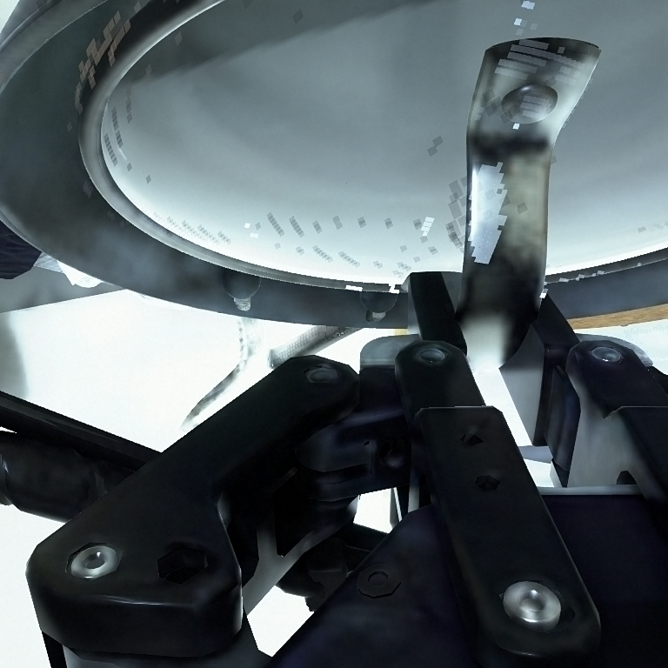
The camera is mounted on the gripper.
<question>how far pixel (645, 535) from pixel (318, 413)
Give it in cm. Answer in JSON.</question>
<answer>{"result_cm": 4.7}</answer>
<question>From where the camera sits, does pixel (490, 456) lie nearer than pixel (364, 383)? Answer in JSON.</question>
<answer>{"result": true}</answer>
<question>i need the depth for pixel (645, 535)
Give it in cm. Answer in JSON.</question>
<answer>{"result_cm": 9.0}</answer>
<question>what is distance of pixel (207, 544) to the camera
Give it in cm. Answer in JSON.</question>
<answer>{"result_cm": 8.4}</answer>
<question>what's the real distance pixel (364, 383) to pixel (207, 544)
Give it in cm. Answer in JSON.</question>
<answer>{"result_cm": 4.9}</answer>
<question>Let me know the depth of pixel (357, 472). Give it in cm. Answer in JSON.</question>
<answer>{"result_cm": 12.5}</answer>
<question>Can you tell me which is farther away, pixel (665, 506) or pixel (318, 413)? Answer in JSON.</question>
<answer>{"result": "pixel (318, 413)"}</answer>
